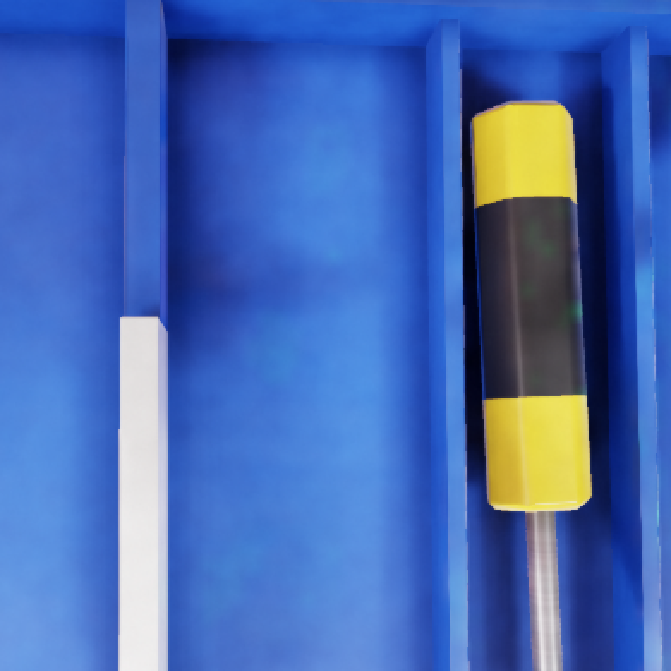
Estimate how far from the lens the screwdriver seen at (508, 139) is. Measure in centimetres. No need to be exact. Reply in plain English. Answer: Estimated at 15 centimeters.
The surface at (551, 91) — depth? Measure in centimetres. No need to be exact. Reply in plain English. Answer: Maybe 16 centimeters.
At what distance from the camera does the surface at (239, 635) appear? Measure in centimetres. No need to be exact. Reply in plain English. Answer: About 15 centimeters from the camera.
